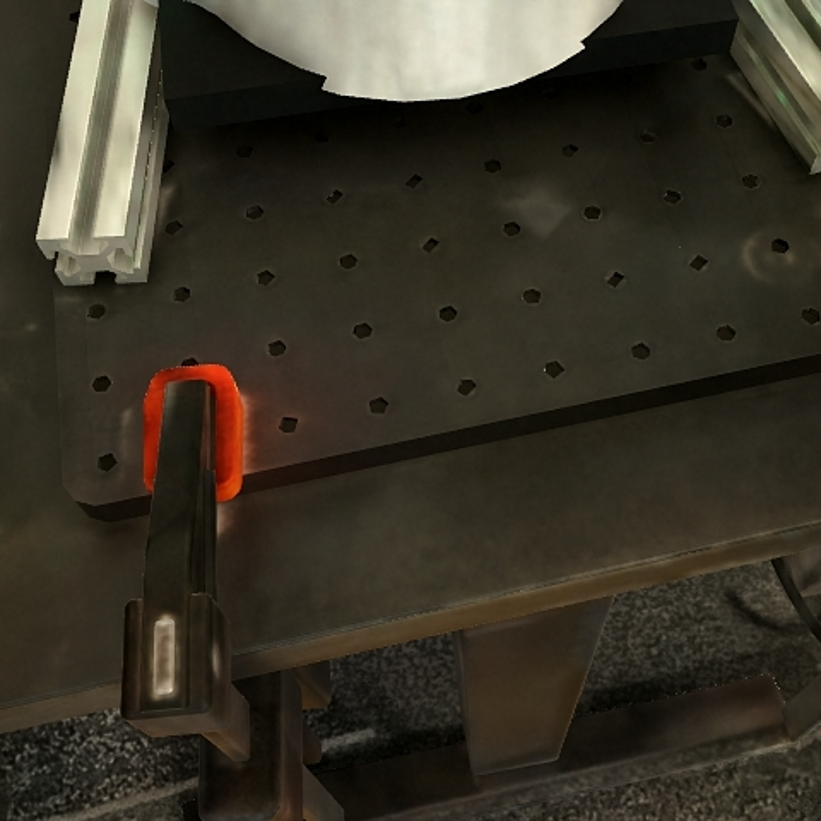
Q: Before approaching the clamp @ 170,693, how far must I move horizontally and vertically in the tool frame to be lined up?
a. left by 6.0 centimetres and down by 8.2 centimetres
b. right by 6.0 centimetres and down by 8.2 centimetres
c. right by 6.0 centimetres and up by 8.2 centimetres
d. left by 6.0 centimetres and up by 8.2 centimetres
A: a. left by 6.0 centimetres and down by 8.2 centimetres
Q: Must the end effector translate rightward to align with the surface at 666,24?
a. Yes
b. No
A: a. Yes
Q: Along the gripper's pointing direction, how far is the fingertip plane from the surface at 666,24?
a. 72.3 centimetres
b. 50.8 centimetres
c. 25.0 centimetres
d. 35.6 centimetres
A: c. 25.0 centimetres
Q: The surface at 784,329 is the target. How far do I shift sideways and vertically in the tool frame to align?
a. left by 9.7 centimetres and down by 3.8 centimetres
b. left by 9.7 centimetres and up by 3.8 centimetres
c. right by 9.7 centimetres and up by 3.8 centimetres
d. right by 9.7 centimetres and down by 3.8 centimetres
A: d. right by 9.7 centimetres and down by 3.8 centimetres
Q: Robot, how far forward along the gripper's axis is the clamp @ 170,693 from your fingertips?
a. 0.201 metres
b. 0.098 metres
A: b. 0.098 metres
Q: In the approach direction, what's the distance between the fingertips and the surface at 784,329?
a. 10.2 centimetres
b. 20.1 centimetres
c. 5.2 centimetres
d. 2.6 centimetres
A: b. 20.1 centimetres
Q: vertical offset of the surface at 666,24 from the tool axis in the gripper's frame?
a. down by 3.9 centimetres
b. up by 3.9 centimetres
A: b. up by 3.9 centimetres
